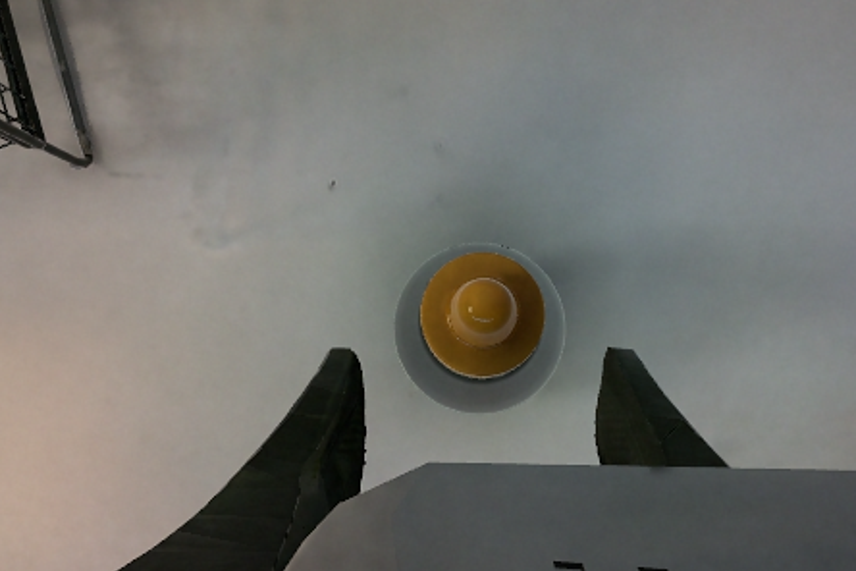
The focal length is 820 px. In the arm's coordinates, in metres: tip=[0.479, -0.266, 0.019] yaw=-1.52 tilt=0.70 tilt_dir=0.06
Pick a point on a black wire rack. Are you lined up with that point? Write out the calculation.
Black wire rack: pixel (62, 66)
Spot straight below the gripper: (477, 379)
Gap right in the image ≈ -0.178 m
Gap up in the image ≈ 0.133 m
Image right, in the arm's axes = (cos(yaw), sin(yaw)) = (cos(-1.52), sin(-1.52)) = (0.051, -0.999)
Image up, in the arm's axes = (-sin(yaw), cos(yaw)) = (0.999, 0.051)
Move = gap right × image right + gap up × image up = -0.178 × (0.051, -0.999) + 0.133 × (0.999, 0.051) = (0.124, 0.185) m
New position = tip + move = (0.479, -0.266) + (0.124, 0.185) = (0.603, -0.081) m
Length of the move = √(0.124² + 0.185²) = 0.223 m
Lined up (within 0.02 m)? 0.223 ≥ 0.02, so no
